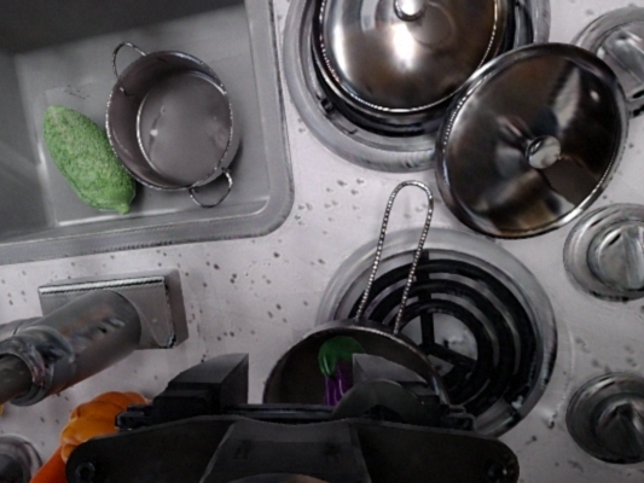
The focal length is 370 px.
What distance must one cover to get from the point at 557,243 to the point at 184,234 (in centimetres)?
21.1

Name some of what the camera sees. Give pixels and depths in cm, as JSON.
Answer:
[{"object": "silver metal pot", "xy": [180, 121], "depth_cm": 28.0}, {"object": "silver lid", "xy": [527, 158], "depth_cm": 17.2}, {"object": "green bitter melon", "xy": [70, 129], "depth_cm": 25.3}, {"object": "silver faucet", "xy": [114, 323], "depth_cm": 19.8}]

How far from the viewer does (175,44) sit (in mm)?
275

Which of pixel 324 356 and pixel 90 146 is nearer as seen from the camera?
pixel 324 356

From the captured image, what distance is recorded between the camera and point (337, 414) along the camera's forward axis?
9.3 cm

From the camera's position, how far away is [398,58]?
0.169 meters

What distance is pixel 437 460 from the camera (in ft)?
0.270

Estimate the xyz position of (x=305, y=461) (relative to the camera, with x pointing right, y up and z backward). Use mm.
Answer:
(-3, -38, -63)

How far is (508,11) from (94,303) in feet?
0.838

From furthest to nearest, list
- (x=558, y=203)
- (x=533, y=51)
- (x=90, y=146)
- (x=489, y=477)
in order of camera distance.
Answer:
(x=90, y=146) > (x=558, y=203) > (x=533, y=51) > (x=489, y=477)

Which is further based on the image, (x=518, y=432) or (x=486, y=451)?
(x=518, y=432)

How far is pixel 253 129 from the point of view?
0.277 metres

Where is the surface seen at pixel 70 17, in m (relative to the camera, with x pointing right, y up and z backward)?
(-0.177, 0.157, -0.252)

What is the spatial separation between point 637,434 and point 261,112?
257 mm

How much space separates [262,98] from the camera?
0.667 ft

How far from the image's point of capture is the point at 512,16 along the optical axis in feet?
0.560

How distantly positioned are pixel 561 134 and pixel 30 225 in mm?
368

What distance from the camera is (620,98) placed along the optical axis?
0.175 meters
